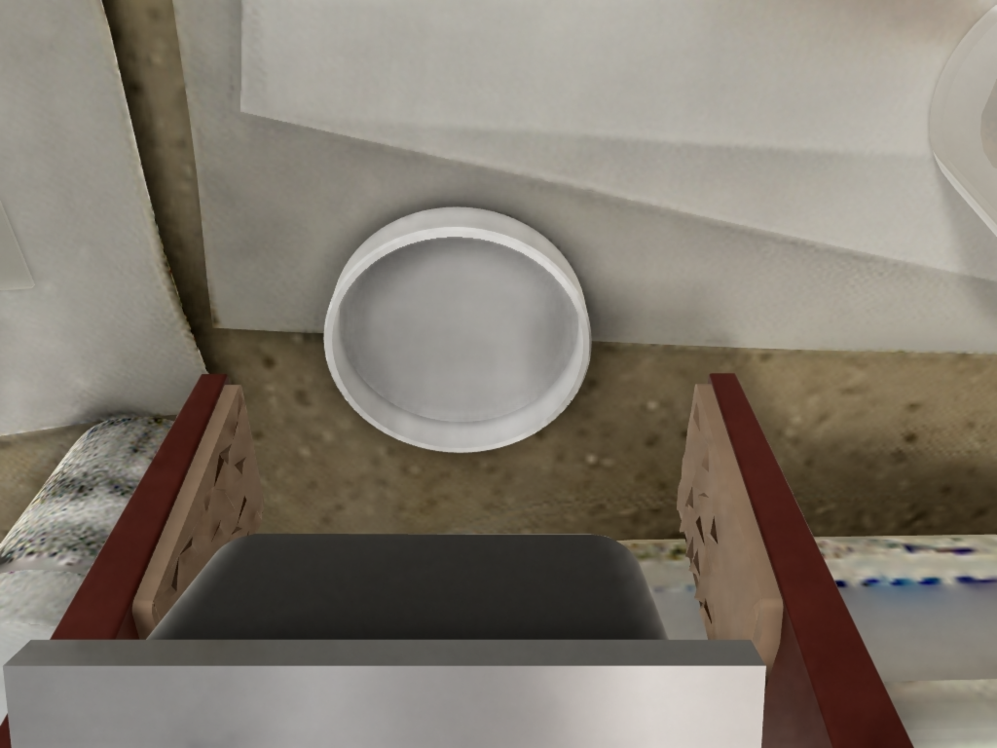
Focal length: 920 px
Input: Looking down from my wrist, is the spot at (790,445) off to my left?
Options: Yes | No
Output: No
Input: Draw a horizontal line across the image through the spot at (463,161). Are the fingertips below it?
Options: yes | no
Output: yes
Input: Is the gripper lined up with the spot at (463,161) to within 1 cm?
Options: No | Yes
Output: No
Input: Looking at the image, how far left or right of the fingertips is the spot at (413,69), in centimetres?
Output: Left by 0.8 cm.
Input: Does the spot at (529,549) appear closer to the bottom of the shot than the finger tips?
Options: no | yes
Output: yes
